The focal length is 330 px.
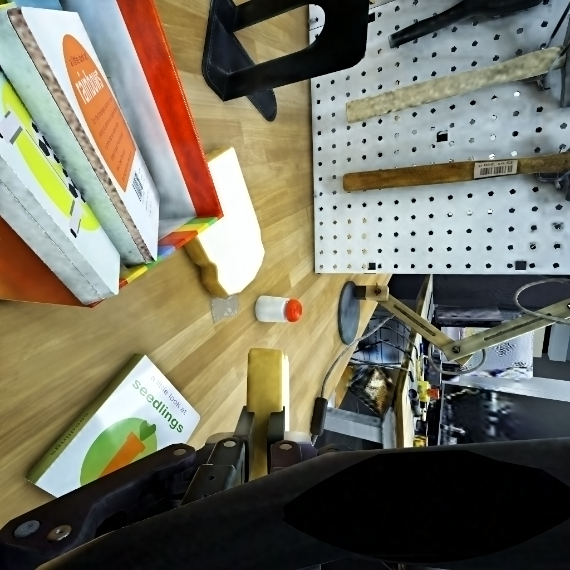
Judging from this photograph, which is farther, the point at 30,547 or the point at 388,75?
the point at 388,75

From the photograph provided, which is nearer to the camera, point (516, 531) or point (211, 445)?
point (516, 531)

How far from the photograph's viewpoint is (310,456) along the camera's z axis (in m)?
0.128

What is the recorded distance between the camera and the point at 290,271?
0.513 meters

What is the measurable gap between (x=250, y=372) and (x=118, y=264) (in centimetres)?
8.2

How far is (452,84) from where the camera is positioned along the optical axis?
421 mm

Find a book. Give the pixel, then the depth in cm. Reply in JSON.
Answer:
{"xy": [84, 145], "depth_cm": 12.6}

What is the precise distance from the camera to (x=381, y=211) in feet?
1.731

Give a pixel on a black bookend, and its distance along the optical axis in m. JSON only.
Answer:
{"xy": [226, 73], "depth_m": 0.361}

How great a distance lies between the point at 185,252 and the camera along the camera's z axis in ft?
1.037

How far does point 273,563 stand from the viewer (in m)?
0.015

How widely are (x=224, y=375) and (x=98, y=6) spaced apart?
0.321m

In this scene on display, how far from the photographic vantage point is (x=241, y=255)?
14.23 inches

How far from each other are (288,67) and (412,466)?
15.11 inches

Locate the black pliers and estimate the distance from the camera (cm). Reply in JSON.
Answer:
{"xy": [508, 6], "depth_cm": 40.5}

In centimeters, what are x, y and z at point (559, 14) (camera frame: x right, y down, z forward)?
(33.8, -33.3, 40.2)

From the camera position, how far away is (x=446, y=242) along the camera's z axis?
48.9 cm

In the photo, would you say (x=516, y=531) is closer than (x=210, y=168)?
Yes

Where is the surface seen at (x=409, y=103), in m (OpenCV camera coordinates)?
(0.170, -0.248, 0.446)

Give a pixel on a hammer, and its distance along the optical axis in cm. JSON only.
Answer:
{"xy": [355, 184], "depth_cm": 50.7}

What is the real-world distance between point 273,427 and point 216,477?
0.165 feet
